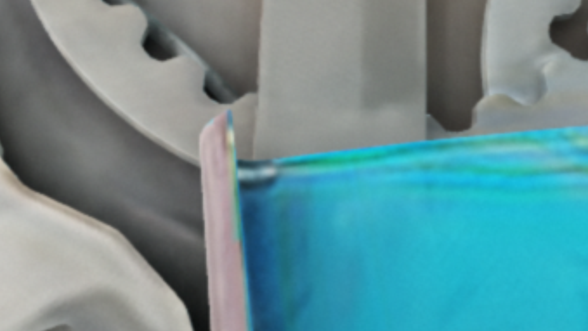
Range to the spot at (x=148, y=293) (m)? Seen from the camera, the spot at (x=148, y=293) lies at a depth of 0.131 m.
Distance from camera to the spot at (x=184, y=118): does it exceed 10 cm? yep
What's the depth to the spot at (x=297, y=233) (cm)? From the viewpoint of this photo, the spot at (x=297, y=233) is 13.5 cm away.
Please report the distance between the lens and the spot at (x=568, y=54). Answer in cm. The spot at (x=568, y=54) appears at a camera distance of 15.8 cm.
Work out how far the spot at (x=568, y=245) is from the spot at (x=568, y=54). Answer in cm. The segment joining the spot at (x=568, y=245) and the spot at (x=568, y=54) has a length of 3.4 cm.
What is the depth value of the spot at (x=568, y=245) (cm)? The distance between the lens and the spot at (x=568, y=245) is 14.1 cm.
